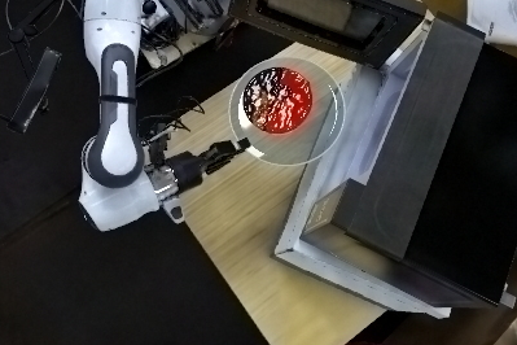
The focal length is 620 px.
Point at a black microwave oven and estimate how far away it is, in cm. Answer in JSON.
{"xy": [446, 201], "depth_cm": 101.9}
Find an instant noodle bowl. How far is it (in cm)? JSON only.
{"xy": [279, 91], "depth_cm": 125.4}
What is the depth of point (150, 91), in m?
2.435
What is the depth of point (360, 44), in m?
1.299
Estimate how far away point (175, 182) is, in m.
1.196
